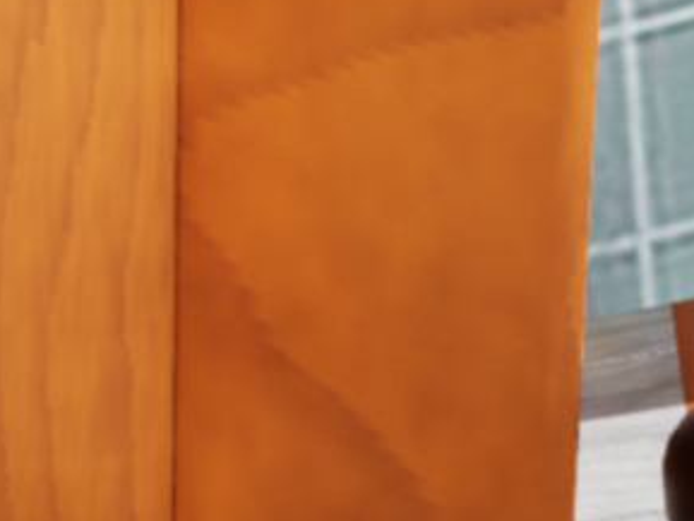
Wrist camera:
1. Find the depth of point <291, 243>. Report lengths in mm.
I'd estimate 102 mm.
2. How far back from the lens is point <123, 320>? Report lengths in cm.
Maybe 10.5 cm.
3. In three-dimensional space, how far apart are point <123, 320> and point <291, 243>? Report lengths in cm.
Straight line: 1.4 cm.
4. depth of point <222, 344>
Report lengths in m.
Around 0.106 m.
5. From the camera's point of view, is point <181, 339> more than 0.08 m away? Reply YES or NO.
YES
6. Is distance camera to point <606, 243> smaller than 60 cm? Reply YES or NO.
YES
